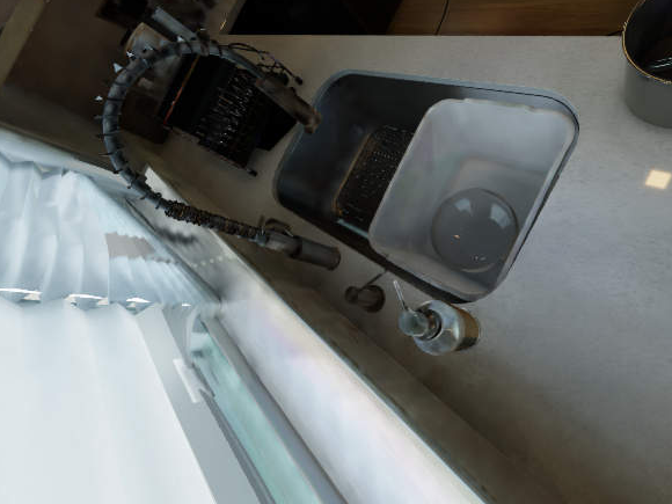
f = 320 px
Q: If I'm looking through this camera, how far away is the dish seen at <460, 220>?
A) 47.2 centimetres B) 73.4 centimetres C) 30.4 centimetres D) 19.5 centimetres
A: B
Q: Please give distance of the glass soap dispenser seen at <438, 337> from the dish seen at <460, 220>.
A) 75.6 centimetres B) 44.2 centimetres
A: B
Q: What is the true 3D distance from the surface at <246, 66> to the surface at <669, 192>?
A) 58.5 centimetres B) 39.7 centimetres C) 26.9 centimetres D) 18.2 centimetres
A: A
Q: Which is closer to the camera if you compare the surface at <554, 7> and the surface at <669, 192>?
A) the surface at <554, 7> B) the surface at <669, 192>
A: B
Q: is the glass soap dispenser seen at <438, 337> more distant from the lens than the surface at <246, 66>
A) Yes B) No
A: B
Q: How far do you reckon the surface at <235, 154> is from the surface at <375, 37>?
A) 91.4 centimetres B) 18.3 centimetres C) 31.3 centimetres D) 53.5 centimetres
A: D
